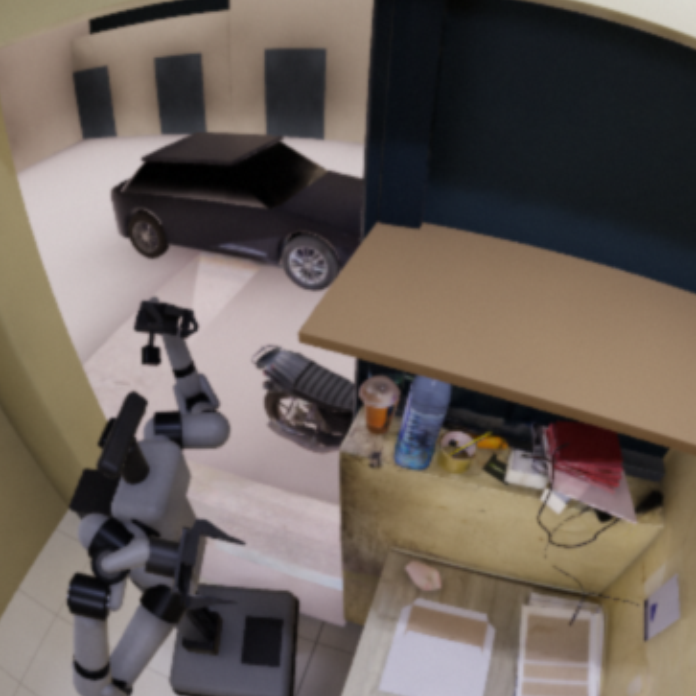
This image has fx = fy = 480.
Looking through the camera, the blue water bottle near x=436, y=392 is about 0.888 m away.
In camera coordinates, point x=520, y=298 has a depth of 0.687 m.
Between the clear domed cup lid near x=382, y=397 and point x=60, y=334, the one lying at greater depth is point x=60, y=334.
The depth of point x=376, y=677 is 0.984 m.
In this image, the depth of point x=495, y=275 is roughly 0.736 m.
